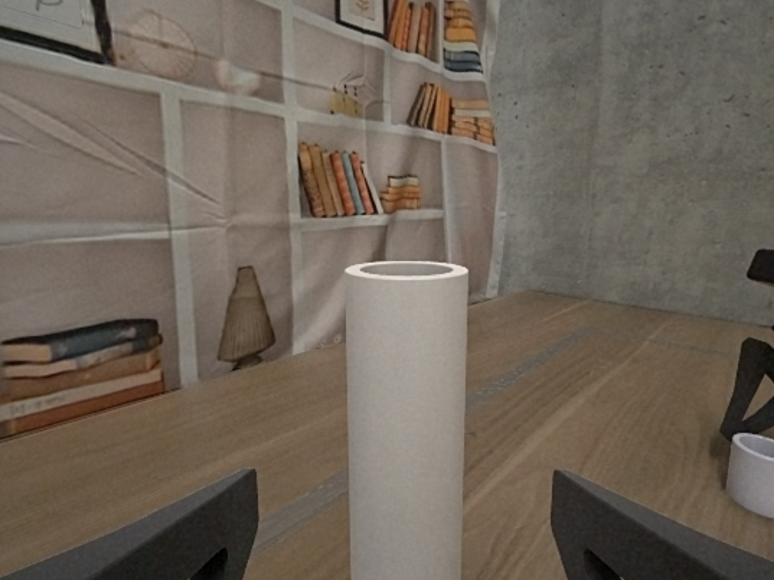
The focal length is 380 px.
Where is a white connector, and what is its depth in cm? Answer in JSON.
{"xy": [753, 476], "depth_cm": 25.5}
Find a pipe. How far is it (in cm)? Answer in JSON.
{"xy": [415, 520], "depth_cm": 7.4}
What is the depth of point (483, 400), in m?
0.413
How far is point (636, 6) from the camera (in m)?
0.763
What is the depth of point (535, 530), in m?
0.243
